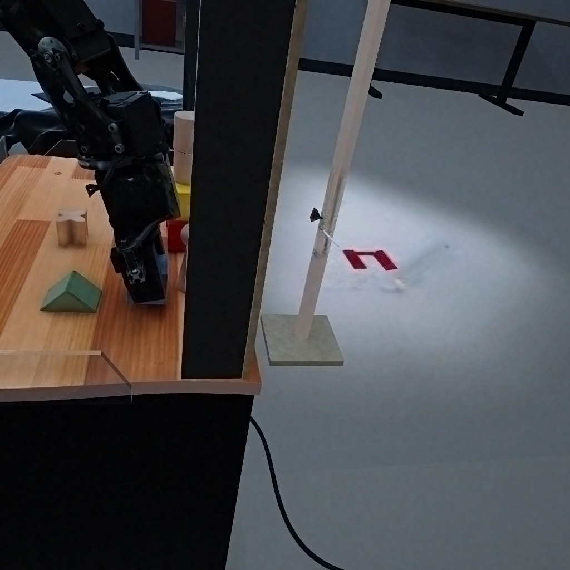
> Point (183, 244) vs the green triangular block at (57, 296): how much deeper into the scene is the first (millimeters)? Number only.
101
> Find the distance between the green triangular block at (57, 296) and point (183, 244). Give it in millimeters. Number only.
133
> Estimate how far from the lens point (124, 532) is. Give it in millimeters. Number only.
419
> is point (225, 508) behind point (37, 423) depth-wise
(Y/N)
Y.
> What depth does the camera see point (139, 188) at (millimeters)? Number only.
332
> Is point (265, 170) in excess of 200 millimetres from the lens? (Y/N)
Y.
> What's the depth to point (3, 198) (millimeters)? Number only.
507
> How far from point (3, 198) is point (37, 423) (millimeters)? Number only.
280
